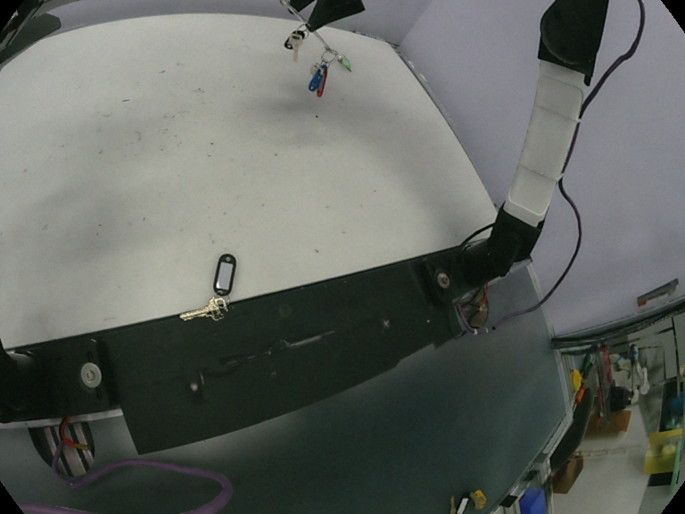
**Question:** From the camera, how far is the point at <524, 152>, in cm?
**Answer:** 26.3 centimetres

**Question:** Compute the depth of the point at <174, 64> in camera coordinates. In cm, please.
**Answer:** 36.4 centimetres

**Question:** what depth is the point at <134, 19> at
In cm, please.
**Answer:** 36.1 centimetres

**Question:** What's the distance to the point at <331, 294> from the camera position, in cm?
**Answer:** 33.8 centimetres

